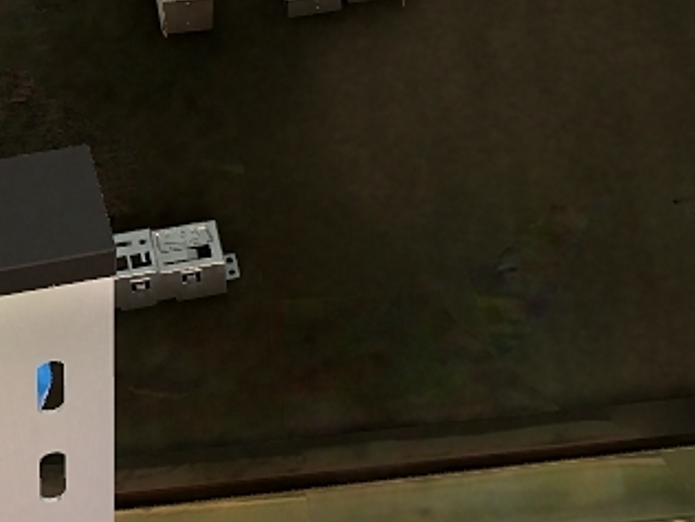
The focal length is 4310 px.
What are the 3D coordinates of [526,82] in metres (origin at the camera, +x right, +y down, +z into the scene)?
(0.089, -0.088, 2.144)

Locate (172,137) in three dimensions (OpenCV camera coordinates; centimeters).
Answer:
(-8.6, -6.1, 212.8)

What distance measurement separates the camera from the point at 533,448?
2005 mm

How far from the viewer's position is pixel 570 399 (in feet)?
6.675

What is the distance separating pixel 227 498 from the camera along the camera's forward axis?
6.548 feet

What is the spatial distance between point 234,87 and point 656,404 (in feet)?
0.927

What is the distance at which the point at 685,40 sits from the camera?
7.079ft

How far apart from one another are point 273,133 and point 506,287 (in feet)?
0.482

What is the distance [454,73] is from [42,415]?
811 millimetres

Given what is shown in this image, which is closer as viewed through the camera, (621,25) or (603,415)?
(603,415)

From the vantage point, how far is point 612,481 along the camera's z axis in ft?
6.555

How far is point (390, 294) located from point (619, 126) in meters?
0.150

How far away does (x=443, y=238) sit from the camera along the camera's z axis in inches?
82.27

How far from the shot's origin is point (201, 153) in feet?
6.963

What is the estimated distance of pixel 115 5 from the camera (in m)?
2.177

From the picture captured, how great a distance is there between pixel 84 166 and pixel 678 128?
33.16 inches

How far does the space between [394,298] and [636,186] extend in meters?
0.135

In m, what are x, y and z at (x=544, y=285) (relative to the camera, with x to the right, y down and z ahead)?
(0.094, 0.012, 2.073)

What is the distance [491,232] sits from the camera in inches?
82.34
